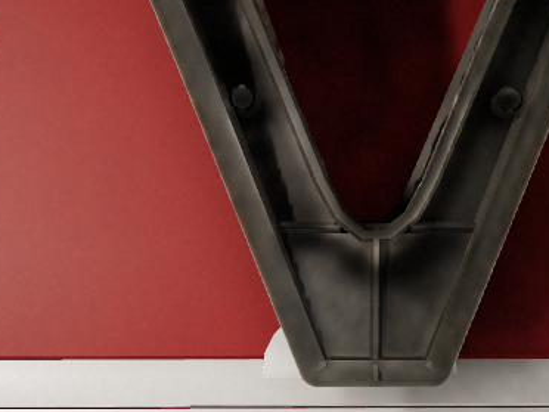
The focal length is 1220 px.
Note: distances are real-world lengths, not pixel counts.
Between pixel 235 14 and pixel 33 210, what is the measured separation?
0.048 metres

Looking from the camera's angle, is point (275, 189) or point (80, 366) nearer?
point (275, 189)

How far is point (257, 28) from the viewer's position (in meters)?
0.114

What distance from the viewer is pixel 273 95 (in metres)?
0.122

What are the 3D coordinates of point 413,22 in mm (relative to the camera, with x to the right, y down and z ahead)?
(19, -24, 162)

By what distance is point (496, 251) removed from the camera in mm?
118

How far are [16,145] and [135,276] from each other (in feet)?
0.079

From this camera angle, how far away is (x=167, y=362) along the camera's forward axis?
0.149m

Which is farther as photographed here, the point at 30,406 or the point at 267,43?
the point at 30,406

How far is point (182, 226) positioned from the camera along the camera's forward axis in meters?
0.155

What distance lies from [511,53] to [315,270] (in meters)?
0.029

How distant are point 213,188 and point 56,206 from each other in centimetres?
2.0

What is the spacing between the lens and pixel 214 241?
15.4cm

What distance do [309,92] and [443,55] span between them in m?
0.018

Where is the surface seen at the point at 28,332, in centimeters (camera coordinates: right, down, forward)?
(-3.0, 1.5, 15.1)

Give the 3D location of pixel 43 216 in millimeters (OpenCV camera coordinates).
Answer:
(-29, 1, 157)

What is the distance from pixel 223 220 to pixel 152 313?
0.015 m

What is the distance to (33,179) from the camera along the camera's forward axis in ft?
0.521

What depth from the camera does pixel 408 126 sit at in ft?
0.516

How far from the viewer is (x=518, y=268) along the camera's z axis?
0.491 ft
